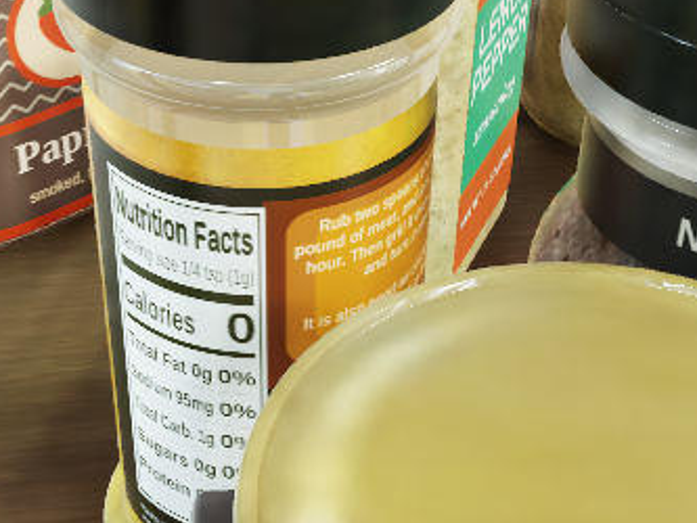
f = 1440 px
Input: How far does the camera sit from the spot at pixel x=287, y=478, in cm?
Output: 13.4 centimetres.
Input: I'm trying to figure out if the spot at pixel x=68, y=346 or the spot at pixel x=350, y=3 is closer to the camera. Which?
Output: The spot at pixel x=350, y=3.
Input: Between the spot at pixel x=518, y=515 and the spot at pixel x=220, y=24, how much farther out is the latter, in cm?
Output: 3.5 centimetres.
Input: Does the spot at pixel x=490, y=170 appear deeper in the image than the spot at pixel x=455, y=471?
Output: Yes.
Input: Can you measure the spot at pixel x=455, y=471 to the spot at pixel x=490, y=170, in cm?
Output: 18.3 centimetres.
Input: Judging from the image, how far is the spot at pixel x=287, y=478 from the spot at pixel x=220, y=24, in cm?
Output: 5.8 centimetres.
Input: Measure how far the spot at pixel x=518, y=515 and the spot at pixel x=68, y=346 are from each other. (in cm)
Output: 18.7 centimetres.
